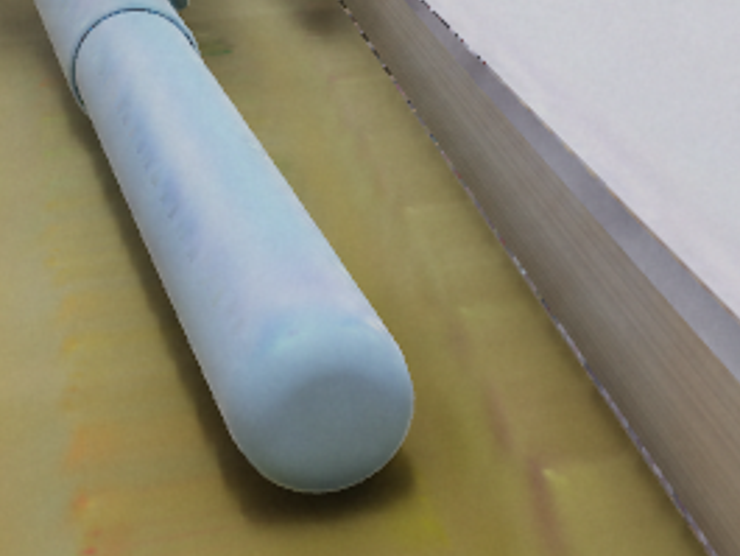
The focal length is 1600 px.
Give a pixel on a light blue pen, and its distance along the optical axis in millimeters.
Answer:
[269,386], 94 millimeters

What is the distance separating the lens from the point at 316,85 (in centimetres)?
18.2

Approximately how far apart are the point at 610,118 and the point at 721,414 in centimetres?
3.5

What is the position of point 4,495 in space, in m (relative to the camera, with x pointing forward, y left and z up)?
(0.102, 0.023, -0.014)

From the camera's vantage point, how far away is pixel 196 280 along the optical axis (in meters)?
0.108

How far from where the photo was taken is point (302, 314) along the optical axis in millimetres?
96

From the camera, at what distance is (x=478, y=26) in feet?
0.472

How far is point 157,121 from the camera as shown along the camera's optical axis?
133 mm

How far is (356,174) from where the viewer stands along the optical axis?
154mm

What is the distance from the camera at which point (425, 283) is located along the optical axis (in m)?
0.129

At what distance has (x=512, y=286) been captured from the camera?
128 mm

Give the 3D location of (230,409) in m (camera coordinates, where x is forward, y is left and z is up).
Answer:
(0.097, 0.008, -0.008)
